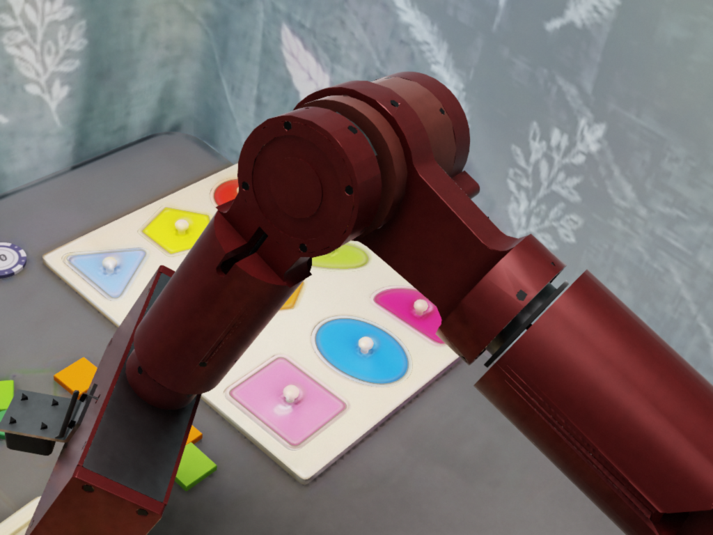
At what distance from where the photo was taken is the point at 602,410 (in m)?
0.358

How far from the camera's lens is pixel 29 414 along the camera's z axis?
495 millimetres

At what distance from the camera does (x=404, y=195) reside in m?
0.396

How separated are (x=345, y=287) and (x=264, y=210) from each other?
0.390 meters

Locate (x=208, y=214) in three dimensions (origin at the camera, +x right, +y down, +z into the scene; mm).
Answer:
(-126, -45, 824)

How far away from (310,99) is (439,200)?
2.74 inches

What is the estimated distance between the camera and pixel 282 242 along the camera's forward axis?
1.279 feet

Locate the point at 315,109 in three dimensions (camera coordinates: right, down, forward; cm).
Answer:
(-1.6, -6.2, 37.8)

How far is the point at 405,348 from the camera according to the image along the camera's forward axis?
734 mm

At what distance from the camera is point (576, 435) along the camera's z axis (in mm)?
363

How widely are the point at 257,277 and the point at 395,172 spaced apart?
0.070 m

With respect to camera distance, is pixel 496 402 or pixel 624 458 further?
pixel 496 402

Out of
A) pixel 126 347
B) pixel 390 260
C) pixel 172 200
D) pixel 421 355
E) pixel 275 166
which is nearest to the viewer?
pixel 275 166

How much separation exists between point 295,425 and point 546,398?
0.323 meters

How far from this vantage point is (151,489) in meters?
0.425

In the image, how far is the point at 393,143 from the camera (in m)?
0.385

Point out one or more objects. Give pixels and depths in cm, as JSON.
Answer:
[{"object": "wooden shape peg board", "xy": [363, 400], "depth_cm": 68.7}]

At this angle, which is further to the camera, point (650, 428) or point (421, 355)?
point (421, 355)
